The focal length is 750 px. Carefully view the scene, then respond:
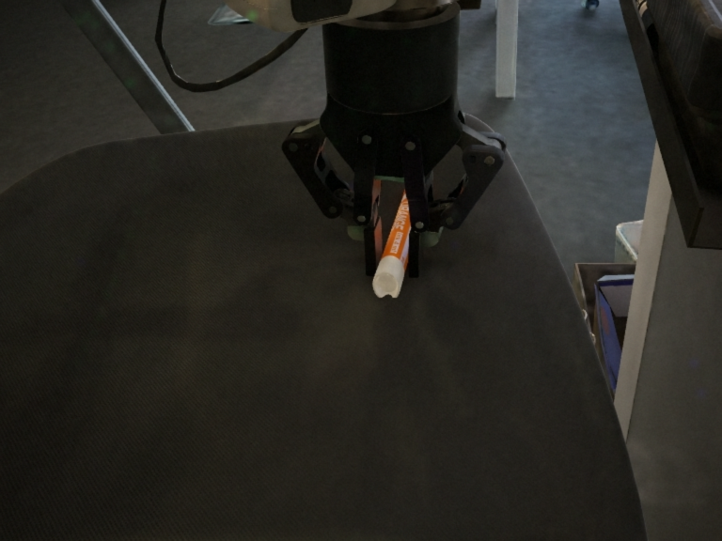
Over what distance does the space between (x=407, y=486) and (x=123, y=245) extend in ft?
1.009

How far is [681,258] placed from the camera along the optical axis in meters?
0.623

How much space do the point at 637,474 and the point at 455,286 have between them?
16.74 inches

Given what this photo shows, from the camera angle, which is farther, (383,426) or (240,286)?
(240,286)

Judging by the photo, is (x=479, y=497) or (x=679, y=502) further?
(x=679, y=502)

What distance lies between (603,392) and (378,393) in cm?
12.7

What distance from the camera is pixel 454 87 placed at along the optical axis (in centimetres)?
41.7

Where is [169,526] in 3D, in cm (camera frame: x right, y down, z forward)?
(-8.6, 11.6, 34.0)

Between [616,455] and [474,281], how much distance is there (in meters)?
0.147

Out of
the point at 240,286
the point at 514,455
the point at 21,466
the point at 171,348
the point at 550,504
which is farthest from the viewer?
the point at 240,286

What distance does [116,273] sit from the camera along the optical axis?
52.9 centimetres

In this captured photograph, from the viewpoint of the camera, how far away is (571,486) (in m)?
0.346

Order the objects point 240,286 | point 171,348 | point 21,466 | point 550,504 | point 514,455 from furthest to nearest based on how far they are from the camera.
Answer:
point 240,286
point 171,348
point 21,466
point 514,455
point 550,504

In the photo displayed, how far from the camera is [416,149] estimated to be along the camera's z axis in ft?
1.421

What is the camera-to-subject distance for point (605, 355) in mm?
1107

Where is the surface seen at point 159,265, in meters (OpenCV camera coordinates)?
(-0.142, -0.004, 0.530)

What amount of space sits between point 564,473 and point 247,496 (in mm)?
149

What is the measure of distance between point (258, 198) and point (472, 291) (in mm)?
196

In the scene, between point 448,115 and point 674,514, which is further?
point 674,514

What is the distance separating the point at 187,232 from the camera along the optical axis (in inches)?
21.95

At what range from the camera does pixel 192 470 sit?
0.370 meters

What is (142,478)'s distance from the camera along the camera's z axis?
0.368 m

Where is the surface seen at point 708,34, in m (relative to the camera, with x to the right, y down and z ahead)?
(0.112, -0.076, 0.243)
